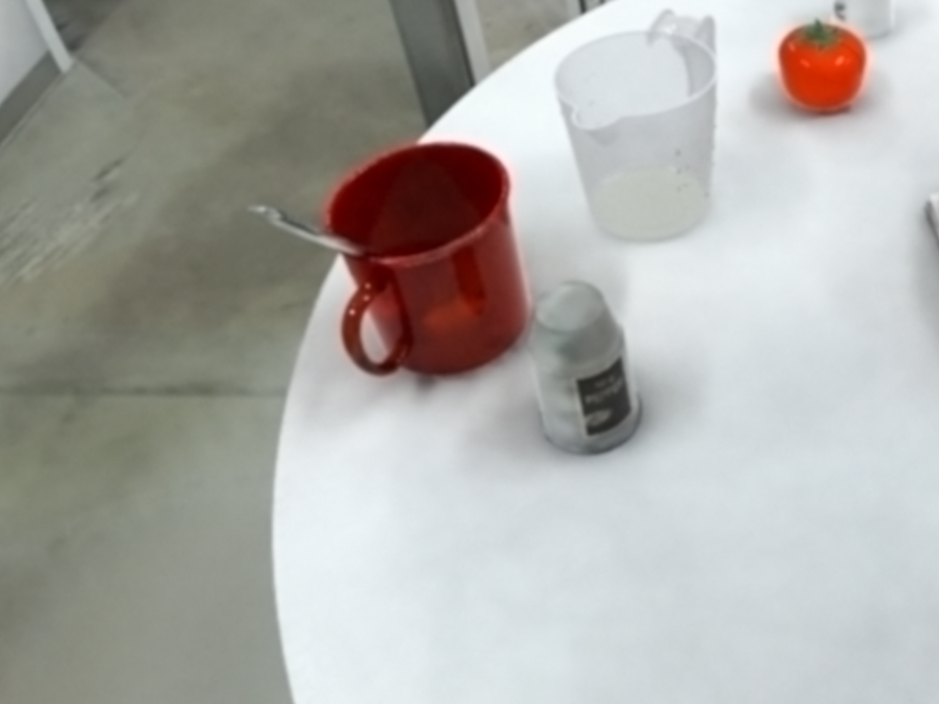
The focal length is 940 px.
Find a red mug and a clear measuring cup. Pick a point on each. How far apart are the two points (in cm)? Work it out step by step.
Red mug: pixel (433, 292), depth: about 40.0 cm
Clear measuring cup: pixel (647, 134), depth: about 42.1 cm
Offset in the image plane: about 12.3 cm
Depth offset = 42.1 - 40.0 = 2.1 cm
Distance = sqrt(offset in the image plane^2 + depth offset^2) = sqrt(12.3^2 + 2.1^2) = 12.5 cm
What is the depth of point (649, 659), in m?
0.34
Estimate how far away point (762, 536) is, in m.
0.36
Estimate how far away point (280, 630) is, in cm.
37.3
